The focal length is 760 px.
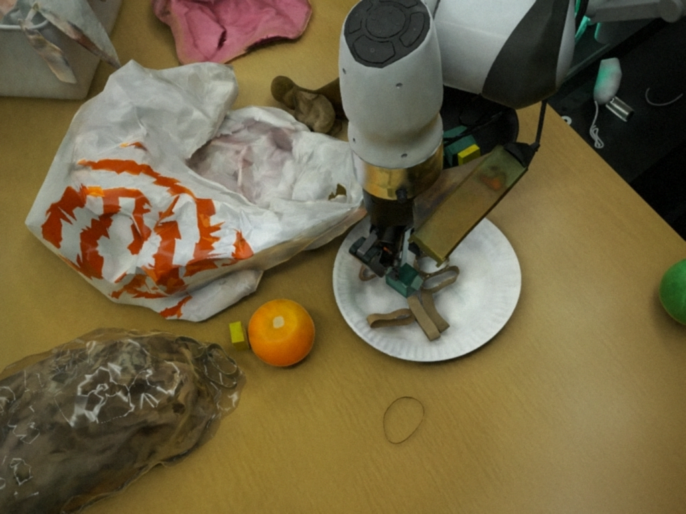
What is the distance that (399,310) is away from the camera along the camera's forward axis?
2.942ft

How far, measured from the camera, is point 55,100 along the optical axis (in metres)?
1.15

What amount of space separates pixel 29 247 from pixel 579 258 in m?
0.71

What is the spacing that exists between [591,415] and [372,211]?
0.33m

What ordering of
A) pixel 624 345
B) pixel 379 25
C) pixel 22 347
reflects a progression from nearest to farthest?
pixel 379 25 → pixel 624 345 → pixel 22 347

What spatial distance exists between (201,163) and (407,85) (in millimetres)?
511

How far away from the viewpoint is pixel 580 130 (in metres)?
1.18

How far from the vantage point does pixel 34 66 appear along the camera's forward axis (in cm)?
108.1

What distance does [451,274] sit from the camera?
0.93 metres

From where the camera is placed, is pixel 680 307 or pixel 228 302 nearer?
pixel 680 307

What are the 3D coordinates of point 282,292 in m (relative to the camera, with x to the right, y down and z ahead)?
(-0.075, 0.044, 0.943)

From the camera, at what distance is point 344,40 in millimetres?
603

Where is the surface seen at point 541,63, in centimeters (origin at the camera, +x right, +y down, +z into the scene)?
(16.4, -16.0, 62.8)

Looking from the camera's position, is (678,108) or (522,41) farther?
(678,108)

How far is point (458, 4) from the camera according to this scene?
644 millimetres

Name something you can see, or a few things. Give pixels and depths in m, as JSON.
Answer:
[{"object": "orange toy", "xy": [287, 323], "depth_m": 0.854}, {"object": "yellow block", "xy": [238, 337], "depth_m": 0.884}, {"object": "wide rubber band", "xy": [412, 300], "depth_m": 0.895}]

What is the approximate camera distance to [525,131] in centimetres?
104.3

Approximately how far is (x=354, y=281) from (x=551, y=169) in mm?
308
